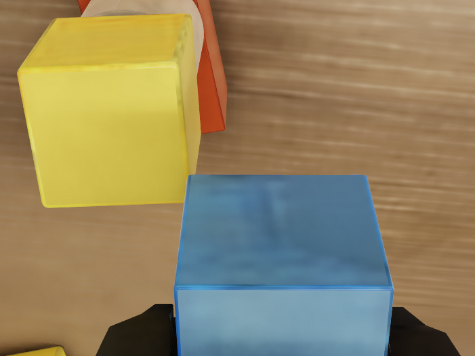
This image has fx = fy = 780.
For the fingers to line up with the yellow cube, the hand should shift 2.7cm to the left.
In the camera picture, the jaws need to travel toward the yellow cube by going up.
The fingertips would draw level with the yellow cube after a forward move of 2.5cm.
